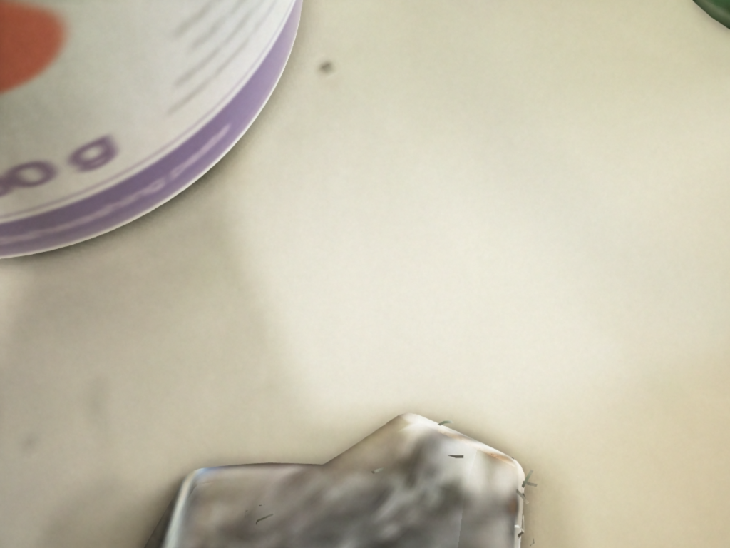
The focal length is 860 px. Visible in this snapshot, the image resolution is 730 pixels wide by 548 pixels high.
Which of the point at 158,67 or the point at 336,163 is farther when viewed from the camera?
the point at 336,163

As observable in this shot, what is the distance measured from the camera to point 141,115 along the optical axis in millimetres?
97

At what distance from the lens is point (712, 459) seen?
0.120m

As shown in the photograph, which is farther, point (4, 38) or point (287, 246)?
point (287, 246)

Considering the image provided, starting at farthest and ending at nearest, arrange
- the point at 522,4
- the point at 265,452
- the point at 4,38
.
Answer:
the point at 522,4
the point at 265,452
the point at 4,38

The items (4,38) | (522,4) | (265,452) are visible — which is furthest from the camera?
(522,4)

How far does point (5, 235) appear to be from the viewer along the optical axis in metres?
0.113

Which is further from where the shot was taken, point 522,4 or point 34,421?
point 522,4

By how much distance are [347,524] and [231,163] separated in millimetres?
56

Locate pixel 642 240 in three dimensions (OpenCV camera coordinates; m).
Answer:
(0.042, -0.005, 0.129)

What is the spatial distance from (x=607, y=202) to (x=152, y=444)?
0.248 ft

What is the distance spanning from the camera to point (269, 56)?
11.7cm

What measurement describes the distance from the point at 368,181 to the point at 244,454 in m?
0.044

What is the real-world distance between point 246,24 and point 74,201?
31mm

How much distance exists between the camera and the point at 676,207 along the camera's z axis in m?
0.131

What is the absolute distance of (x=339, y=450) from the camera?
0.119 metres

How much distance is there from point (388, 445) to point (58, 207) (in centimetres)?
5.3

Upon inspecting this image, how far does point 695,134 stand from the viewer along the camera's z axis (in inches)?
5.29

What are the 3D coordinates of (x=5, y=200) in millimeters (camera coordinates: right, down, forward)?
(-42, -9, 101)

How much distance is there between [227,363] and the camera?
122 mm

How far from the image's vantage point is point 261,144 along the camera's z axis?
0.433 ft

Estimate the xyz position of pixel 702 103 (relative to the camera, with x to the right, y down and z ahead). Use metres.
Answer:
(0.053, -0.027, 0.136)

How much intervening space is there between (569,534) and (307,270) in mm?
52
